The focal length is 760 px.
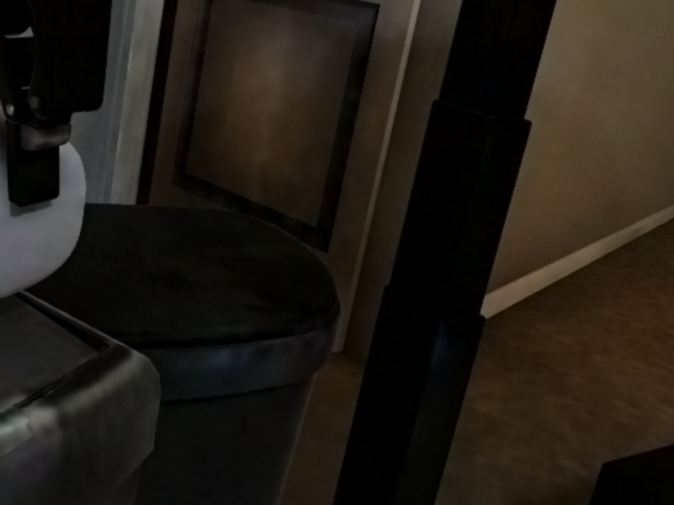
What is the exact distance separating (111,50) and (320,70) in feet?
3.024

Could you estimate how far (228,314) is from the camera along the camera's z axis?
57.7 cm

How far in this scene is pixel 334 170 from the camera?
1739 mm

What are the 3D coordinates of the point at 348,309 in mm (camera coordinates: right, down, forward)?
(23, 128, 1778)

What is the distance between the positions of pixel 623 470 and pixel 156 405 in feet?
3.107

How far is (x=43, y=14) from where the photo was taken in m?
0.261

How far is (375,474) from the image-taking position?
756 mm

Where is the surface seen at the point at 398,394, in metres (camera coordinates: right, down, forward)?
(0.055, 0.129, 0.725)

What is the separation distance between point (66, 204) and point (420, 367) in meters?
0.429

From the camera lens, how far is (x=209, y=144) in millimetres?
1955

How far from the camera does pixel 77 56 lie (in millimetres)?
275

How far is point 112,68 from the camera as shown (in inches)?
33.50

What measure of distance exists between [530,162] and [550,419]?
73.1 centimetres

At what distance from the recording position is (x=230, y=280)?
0.637m

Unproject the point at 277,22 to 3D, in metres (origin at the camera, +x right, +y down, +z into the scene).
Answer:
(-0.141, -0.547, 1.768)

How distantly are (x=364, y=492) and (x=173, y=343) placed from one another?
1.069ft

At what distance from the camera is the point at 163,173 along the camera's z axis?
81.62 inches

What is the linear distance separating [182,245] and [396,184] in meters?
1.028
